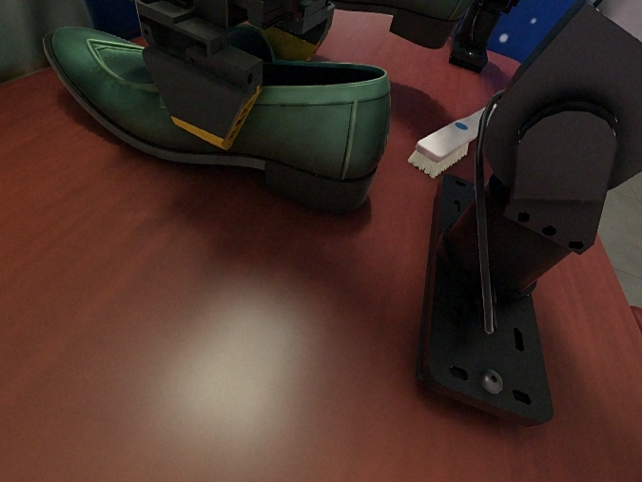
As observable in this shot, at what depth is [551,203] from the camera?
0.137 m

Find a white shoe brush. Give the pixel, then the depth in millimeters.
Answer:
(436, 145), 319 millimeters

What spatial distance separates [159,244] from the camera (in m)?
0.209

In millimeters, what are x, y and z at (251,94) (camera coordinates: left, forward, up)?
(39, 181, 84)

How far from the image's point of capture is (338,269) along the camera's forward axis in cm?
22.2

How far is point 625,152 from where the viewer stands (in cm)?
12.0

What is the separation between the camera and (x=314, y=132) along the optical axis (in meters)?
0.207

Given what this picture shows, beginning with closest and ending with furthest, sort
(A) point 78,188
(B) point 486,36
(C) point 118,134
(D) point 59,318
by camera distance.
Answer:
(D) point 59,318 < (A) point 78,188 < (C) point 118,134 < (B) point 486,36

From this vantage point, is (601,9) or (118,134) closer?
(601,9)

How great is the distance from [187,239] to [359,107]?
14.2 centimetres

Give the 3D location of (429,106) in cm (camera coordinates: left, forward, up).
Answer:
(-15.6, 43.9, 19.0)

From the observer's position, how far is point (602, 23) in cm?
10.5

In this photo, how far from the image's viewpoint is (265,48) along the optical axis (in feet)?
0.820

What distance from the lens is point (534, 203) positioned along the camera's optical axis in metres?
0.141

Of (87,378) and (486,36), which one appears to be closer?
(87,378)

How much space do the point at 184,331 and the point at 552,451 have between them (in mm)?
214

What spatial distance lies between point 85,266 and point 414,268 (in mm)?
215

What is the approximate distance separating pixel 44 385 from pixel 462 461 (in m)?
0.205
